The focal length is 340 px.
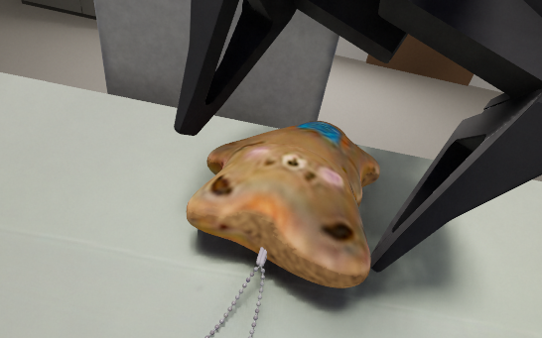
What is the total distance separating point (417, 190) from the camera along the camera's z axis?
13.1 cm

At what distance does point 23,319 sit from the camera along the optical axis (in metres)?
0.121

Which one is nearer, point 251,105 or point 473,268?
point 473,268

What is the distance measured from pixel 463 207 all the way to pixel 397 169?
12.5cm

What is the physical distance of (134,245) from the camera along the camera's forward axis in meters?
0.148

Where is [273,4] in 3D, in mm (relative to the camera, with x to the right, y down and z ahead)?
(1, -68, 137)

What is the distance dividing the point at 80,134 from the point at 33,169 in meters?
0.033

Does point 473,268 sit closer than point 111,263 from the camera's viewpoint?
No

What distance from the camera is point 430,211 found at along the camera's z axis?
0.337 feet

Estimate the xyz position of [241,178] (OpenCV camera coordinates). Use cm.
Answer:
(-1.1, 0.4, 13.5)

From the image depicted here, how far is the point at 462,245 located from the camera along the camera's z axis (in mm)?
172

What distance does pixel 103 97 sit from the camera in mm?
234

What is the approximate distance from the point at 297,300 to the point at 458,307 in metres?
0.073

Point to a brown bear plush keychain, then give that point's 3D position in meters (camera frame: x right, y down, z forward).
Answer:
[308, 185], at (0.015, 0.006, 0.130)

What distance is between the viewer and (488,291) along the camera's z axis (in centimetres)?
15.1

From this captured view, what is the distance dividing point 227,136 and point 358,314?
0.133m

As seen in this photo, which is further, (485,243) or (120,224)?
(485,243)

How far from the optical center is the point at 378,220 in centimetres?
17.8
